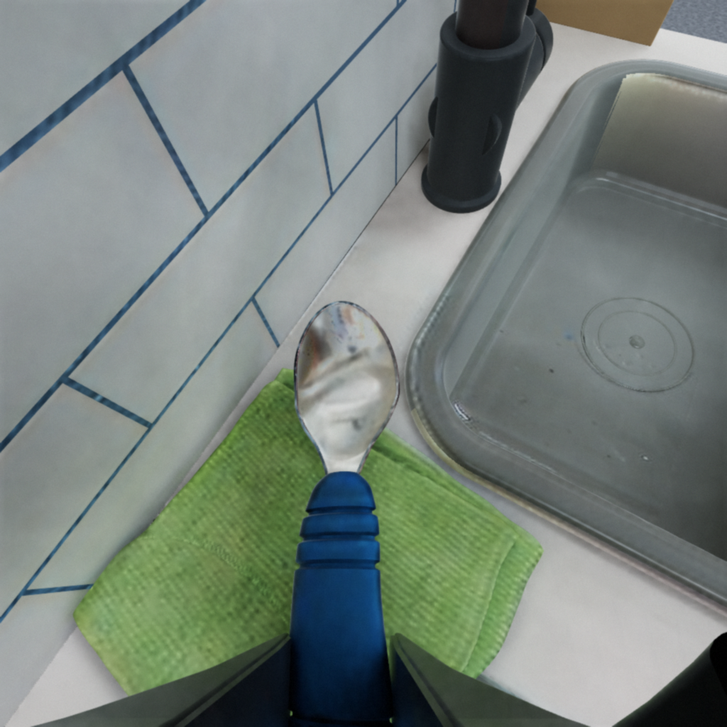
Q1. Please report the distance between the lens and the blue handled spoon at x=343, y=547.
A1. Close to 95 millimetres.

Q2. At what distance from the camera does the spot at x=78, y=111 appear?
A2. Looks like 72 millimetres.

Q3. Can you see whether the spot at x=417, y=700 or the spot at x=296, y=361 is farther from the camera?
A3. Looks like the spot at x=296, y=361.

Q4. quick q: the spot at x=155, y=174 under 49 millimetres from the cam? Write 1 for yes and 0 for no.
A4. 0

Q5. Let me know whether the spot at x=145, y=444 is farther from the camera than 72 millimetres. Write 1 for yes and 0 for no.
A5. 1

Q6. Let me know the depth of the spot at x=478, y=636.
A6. It's about 122 millimetres away.

